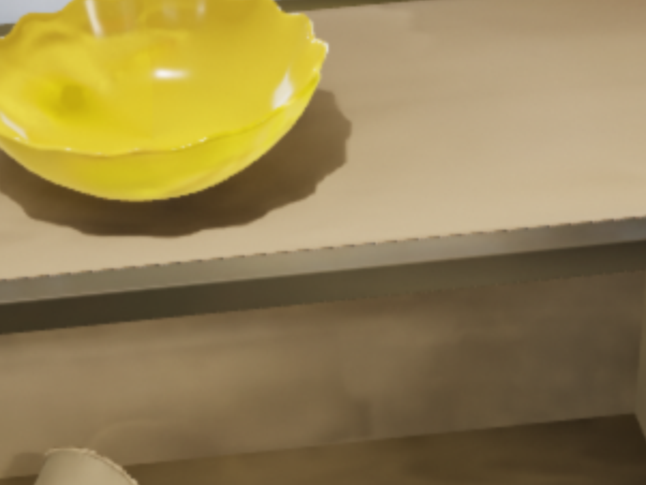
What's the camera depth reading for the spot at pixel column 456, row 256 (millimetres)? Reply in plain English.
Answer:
The spot at pixel column 456, row 256 lies at roughly 738 mm from the camera.
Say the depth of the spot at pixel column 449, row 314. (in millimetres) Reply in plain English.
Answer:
Looking through the camera, the spot at pixel column 449, row 314 is about 1033 mm away.
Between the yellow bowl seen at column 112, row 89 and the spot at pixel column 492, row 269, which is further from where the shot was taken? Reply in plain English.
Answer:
In terms of distance to the camera, between the spot at pixel column 492, row 269 and the yellow bowl seen at column 112, row 89 the larger belongs to the yellow bowl seen at column 112, row 89.
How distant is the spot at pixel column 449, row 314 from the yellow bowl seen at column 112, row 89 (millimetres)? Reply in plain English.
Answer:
Measured point to point, the yellow bowl seen at column 112, row 89 and the spot at pixel column 449, row 314 are 287 mm apart.
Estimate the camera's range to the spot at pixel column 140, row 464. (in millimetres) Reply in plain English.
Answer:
The range from the camera to the spot at pixel column 140, row 464 is 1073 mm.
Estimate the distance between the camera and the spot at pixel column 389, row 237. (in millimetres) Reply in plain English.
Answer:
The camera sees the spot at pixel column 389, row 237 at a depth of 755 mm.
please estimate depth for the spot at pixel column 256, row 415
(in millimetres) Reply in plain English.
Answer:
The spot at pixel column 256, row 415 appears at a camera distance of 1062 mm.
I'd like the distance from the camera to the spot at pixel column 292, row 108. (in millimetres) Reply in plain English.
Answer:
From the viewpoint of this photo, the spot at pixel column 292, row 108 is 774 mm away.
